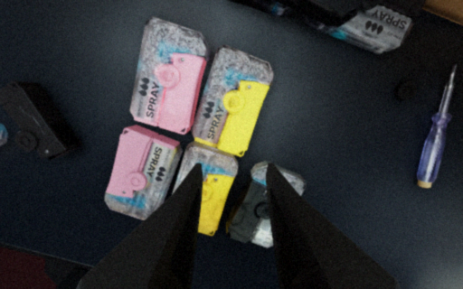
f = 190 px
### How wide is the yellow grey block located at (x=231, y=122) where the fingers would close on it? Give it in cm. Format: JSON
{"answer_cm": 5.5}

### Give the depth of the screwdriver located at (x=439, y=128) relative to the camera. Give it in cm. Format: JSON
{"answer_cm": 20.0}

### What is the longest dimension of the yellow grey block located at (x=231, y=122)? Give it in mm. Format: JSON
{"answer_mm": 91}

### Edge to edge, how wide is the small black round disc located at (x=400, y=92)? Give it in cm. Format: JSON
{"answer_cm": 2.2}

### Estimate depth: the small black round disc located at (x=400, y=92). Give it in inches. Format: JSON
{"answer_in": 7.8}

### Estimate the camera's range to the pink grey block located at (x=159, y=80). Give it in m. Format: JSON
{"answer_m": 0.170}

